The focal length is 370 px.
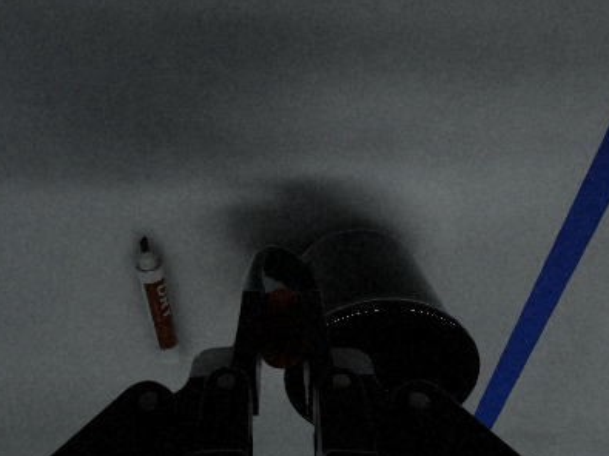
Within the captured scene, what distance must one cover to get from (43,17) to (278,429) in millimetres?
370

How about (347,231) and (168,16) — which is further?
(347,231)

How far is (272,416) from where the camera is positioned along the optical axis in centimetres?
35.0

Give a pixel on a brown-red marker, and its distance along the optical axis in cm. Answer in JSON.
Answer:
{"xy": [147, 258], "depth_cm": 24.7}

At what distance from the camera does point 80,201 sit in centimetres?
24.1

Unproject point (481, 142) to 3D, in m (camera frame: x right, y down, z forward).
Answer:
(0.106, -0.051, 0.239)

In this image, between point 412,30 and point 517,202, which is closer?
point 412,30

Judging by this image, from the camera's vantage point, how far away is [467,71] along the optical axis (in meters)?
0.22

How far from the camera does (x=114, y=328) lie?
0.29 meters

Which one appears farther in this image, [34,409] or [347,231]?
[34,409]

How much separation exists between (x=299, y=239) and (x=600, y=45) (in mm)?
198

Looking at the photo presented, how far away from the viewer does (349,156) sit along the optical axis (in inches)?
9.37

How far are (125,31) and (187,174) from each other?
0.08 meters

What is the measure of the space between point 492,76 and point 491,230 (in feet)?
0.33

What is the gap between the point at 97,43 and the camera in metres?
0.20

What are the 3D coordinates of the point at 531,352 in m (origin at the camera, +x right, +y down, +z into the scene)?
(0.188, 0.105, 0.323)

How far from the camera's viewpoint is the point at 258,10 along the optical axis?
0.656 ft

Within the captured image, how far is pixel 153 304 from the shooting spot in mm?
261
